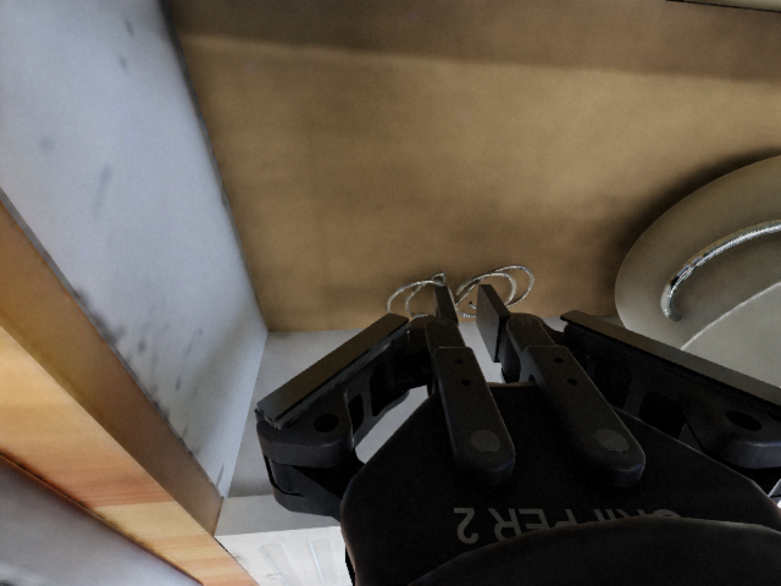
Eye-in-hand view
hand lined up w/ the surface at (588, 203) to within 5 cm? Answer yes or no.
No.
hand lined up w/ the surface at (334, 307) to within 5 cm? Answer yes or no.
No.
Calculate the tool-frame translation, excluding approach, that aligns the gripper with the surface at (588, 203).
Right 5.4 cm, up 4.8 cm.
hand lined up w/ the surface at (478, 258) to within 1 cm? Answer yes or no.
No.
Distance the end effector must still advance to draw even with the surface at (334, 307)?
0.5 cm.
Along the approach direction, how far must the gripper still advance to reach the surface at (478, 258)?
0.8 cm.
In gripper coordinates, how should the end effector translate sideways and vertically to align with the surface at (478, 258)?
Right 0.8 cm, up 2.1 cm.
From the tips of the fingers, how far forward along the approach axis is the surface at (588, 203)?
0.6 cm.
